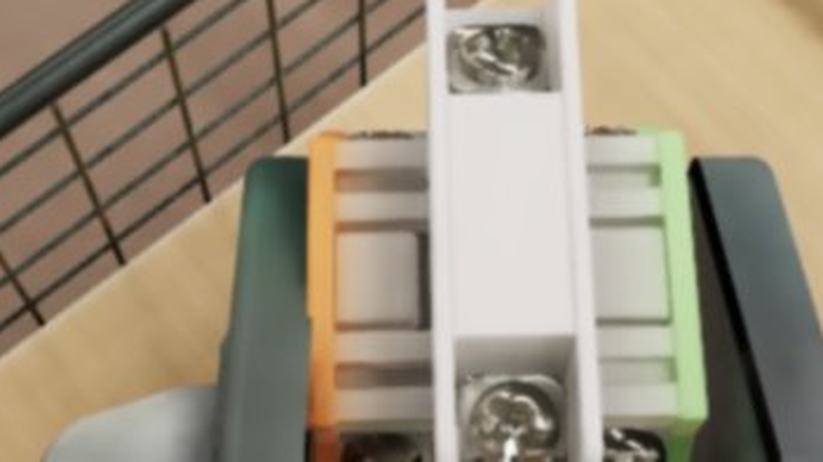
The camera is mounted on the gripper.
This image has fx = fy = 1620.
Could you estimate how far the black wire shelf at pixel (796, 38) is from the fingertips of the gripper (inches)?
3.0 inches.

